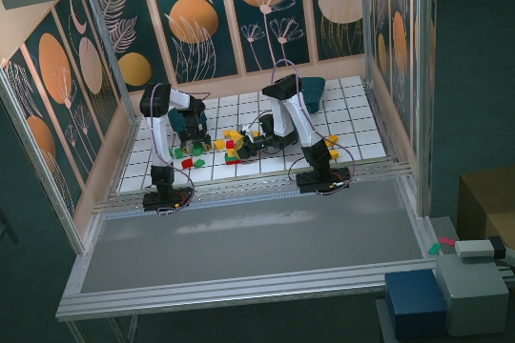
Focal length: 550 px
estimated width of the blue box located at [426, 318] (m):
0.15
